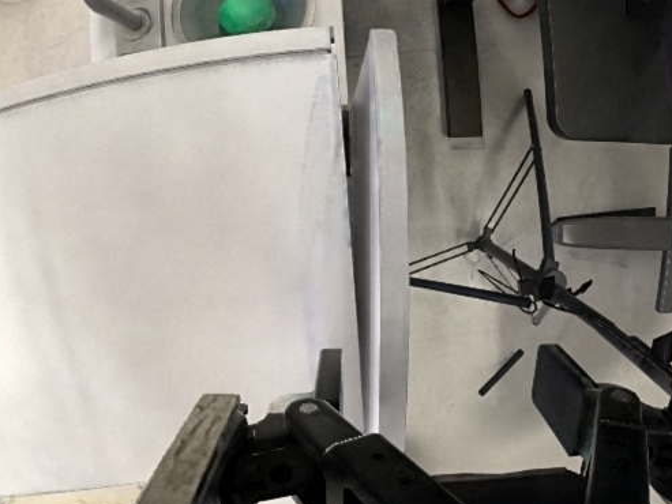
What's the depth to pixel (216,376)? ~209 millimetres
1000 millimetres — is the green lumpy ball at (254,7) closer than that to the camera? yes
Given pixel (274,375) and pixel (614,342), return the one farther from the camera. pixel (614,342)
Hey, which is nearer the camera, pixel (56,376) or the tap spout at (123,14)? pixel (56,376)
